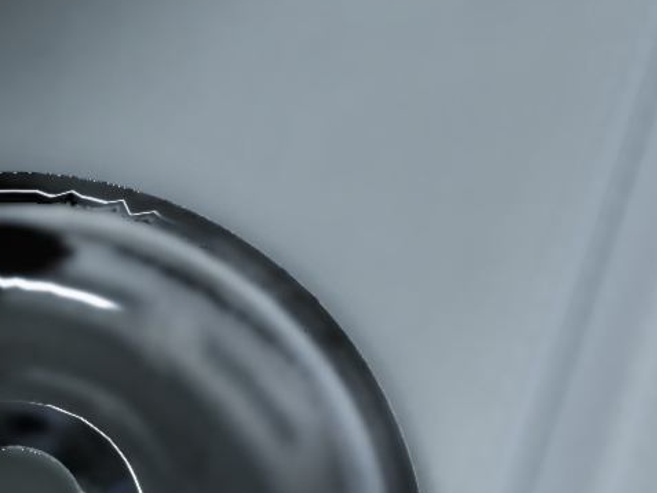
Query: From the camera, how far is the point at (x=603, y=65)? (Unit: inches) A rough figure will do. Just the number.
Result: 12
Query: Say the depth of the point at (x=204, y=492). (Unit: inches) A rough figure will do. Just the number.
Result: 11
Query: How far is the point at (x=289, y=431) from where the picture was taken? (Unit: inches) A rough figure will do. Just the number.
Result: 11
